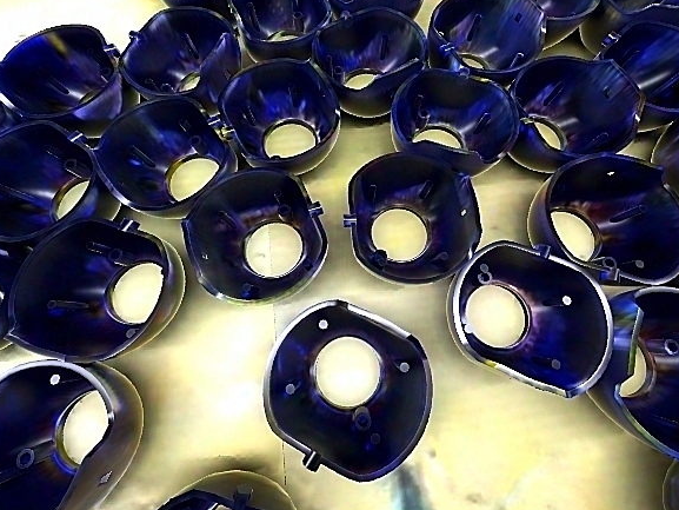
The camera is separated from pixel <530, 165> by 0.15 m.
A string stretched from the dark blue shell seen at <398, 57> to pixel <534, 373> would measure 0.20 m.
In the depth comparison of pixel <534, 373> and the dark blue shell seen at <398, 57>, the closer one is pixel <534, 373>.
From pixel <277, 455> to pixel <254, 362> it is 0.04 m.
